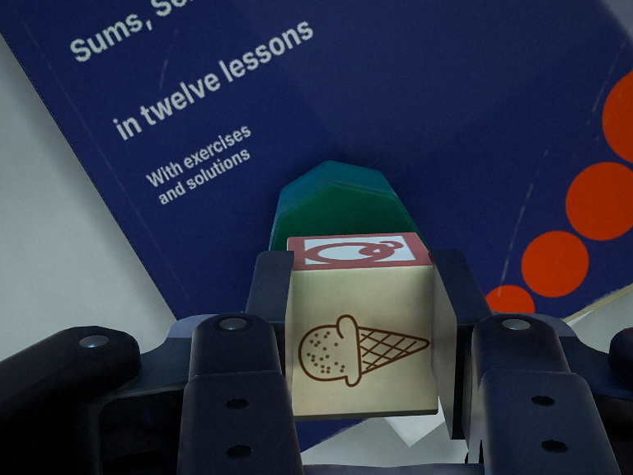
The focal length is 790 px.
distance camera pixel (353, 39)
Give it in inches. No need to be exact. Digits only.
9
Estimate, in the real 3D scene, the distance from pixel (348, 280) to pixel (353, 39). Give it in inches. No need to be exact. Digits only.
4
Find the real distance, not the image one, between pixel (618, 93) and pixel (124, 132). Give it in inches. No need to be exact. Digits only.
6
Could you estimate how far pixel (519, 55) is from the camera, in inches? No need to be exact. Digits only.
9
